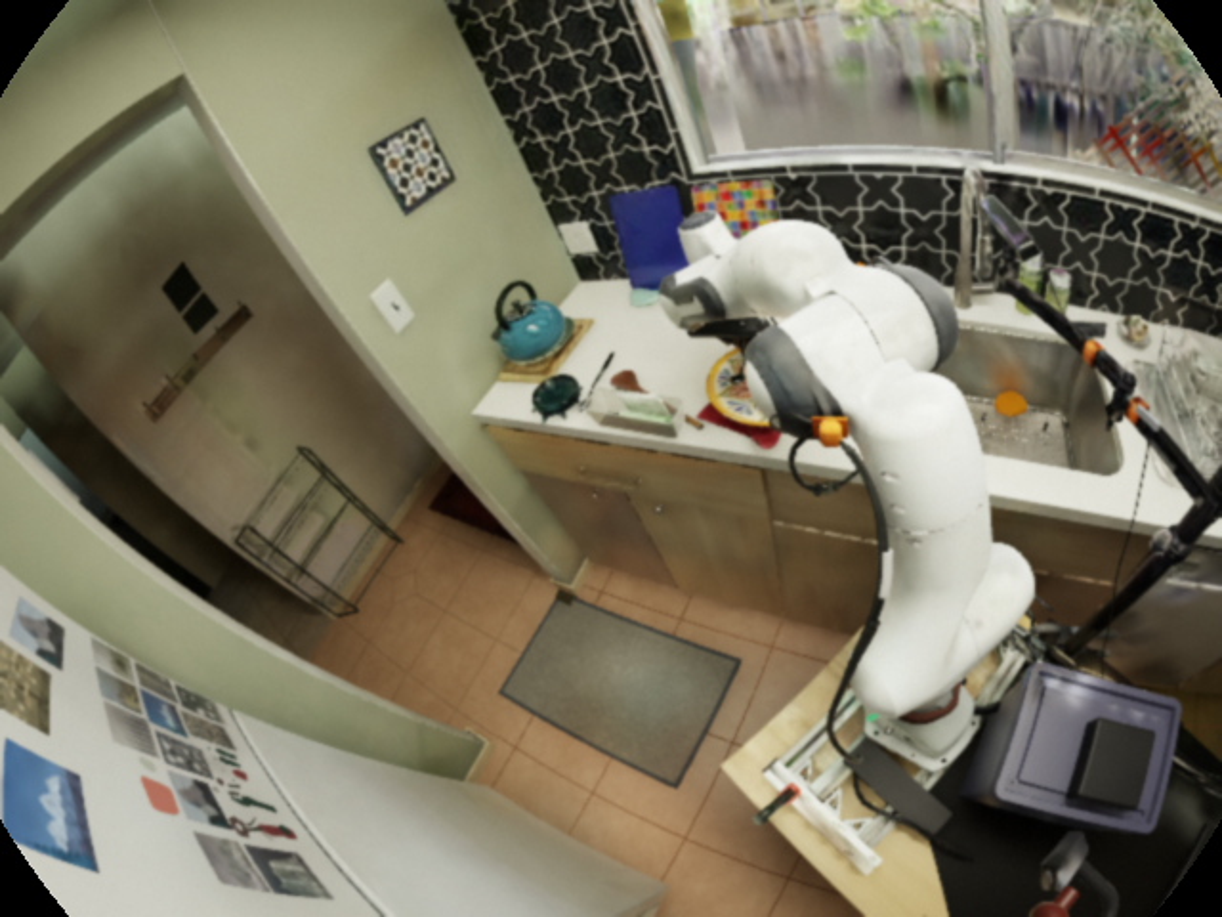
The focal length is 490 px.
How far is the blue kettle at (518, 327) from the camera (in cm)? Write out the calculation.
True span ≈ 18.7 cm
Edges: (498, 349), (545, 301)
Span in pixels = sqrt((545 - 498)^2 + (349 - 301)^2) = 67 px
Distance from the camera = focal length * true span / span in pixels = 490 * 18.7 / 67 = 136.8 cm
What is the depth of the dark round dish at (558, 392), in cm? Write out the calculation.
True span ≈ 12.9 cm
Edges: (539, 414), (575, 378)
Span in pixels = sqrt((575 - 539)^2 + (414 - 378)^2) = 51 px
Distance from the camera = focal length * true span / span in pixels = 490 * 12.9 / 51 = 123.9 cm
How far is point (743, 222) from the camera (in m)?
1.157
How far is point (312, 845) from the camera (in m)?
0.462
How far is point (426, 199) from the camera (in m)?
1.076
